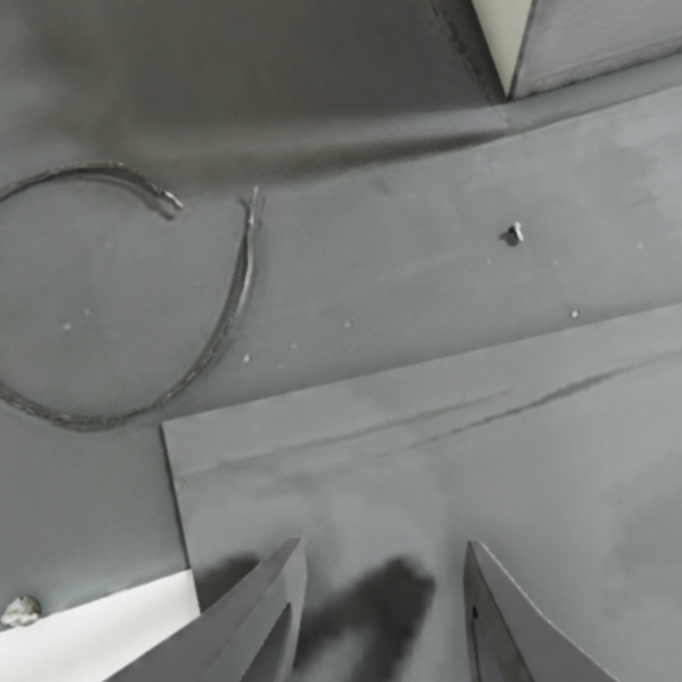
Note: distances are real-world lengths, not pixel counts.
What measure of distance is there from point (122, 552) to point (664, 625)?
0.500 ft

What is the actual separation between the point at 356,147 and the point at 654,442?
0.399 feet

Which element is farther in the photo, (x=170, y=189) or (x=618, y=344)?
(x=170, y=189)

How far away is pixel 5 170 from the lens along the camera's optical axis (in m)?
0.163

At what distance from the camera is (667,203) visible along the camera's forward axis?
0.125m

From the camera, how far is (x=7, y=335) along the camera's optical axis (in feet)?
0.488

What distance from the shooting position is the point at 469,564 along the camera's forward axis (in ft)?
0.287

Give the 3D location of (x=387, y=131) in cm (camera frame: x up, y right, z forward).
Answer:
(5.8, 1.8, 14.6)

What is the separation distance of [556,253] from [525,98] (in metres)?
0.048

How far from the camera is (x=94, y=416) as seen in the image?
137 millimetres

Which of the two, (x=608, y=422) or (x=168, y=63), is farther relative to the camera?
(x=168, y=63)

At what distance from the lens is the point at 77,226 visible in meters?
0.154

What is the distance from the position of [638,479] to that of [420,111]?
125mm

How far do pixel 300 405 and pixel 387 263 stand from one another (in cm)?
4.9

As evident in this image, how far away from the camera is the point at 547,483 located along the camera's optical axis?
0.350 feet

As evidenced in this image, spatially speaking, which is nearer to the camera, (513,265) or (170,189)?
(513,265)

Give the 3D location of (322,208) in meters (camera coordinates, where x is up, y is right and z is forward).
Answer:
(0.035, -0.002, 0.143)

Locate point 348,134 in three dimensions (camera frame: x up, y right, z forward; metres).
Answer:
(0.057, 0.007, 0.148)

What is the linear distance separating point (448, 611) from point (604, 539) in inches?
1.86

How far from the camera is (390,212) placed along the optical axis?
139 mm

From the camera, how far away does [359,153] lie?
0.146m
